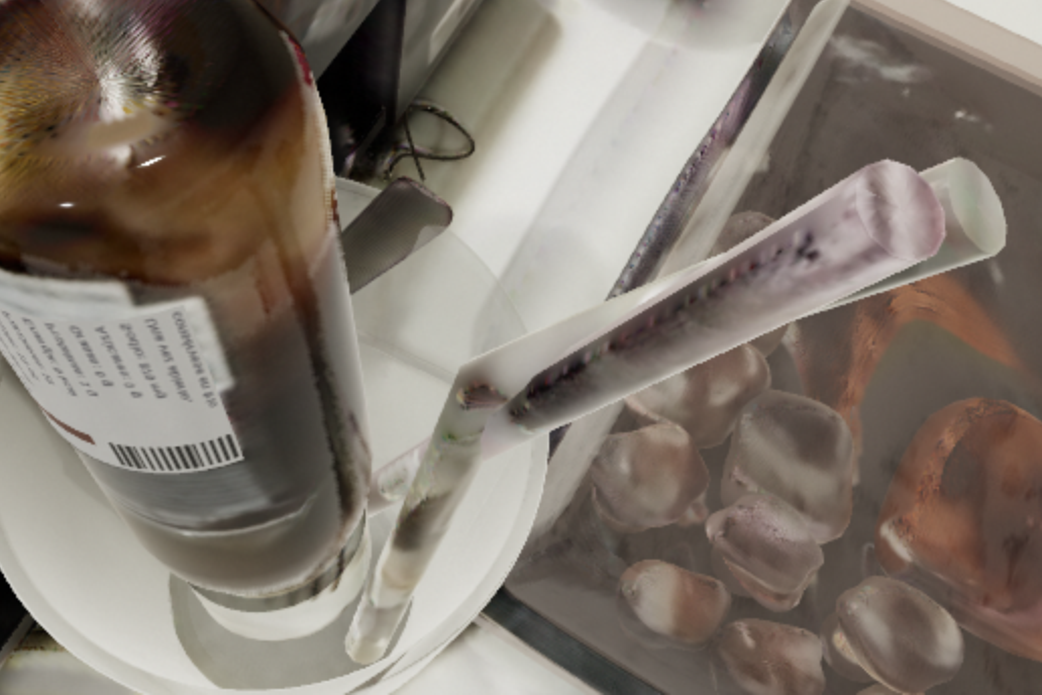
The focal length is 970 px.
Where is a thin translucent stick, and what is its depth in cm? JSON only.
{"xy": [368, 635], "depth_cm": 21.9}
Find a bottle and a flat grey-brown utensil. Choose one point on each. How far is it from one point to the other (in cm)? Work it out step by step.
Bottle: at (126, 263), depth ≈ 9.9 cm
Flat grey-brown utensil: at (380, 231), depth ≈ 16.8 cm
Difference in the image plane ≈ 2.5 cm
Depth difference = 16.8 - 9.9 = 6.9 cm
Distance = √(difference in the image plane² + depth difference²) = √(2.5² + 6.9²) = 7.3 cm
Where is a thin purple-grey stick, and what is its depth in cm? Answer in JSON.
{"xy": [804, 277], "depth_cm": 8.6}
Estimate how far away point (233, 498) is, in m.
0.143
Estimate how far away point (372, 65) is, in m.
0.307
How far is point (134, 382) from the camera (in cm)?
11.5
